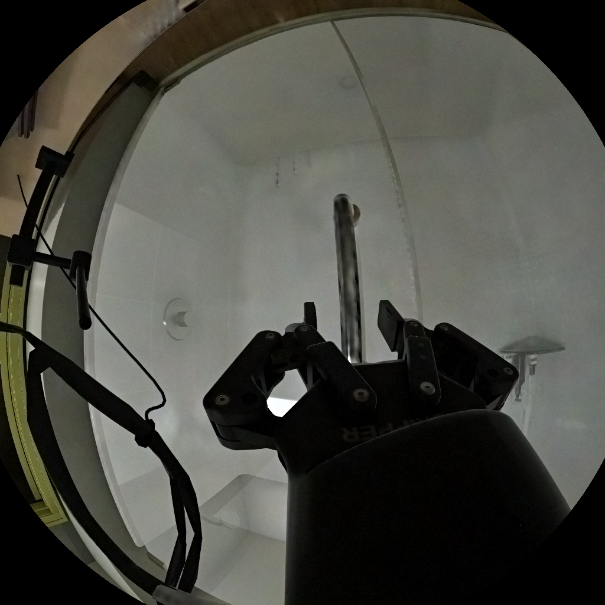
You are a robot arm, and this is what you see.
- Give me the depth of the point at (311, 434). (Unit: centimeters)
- I'd estimate 6.5 cm.
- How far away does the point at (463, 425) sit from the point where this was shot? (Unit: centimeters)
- About 3.4 cm from the camera.
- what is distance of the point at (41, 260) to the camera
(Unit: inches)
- Depth: 8.5 in.
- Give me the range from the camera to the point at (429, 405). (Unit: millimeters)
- Somewhere near 67 mm.
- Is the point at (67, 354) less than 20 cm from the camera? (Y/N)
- N.
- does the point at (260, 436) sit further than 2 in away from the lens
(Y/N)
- Y.
